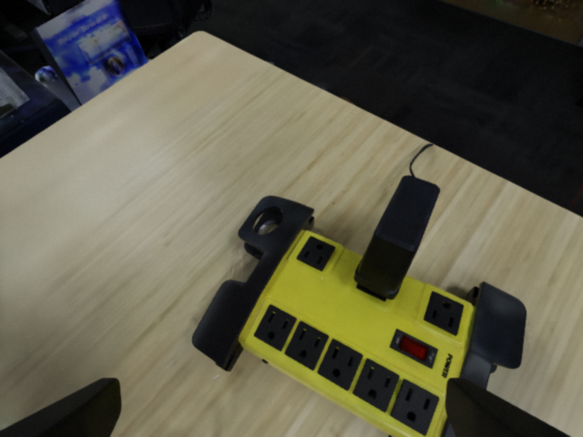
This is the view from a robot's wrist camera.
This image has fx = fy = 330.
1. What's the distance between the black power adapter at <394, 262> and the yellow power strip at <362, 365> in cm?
Estimated: 8.4 centimetres.
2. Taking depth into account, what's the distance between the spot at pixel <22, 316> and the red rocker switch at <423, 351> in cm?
Around 37.4 centimetres.
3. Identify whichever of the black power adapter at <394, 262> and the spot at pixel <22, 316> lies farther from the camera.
The spot at pixel <22, 316> sits farther back.
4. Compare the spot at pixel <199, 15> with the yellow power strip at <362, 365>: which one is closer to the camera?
The yellow power strip at <362, 365> is nearer.
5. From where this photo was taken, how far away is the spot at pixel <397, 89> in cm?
The spot at pixel <397, 89> sits about 166.3 centimetres away.
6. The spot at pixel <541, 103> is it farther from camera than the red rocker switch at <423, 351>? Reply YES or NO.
YES
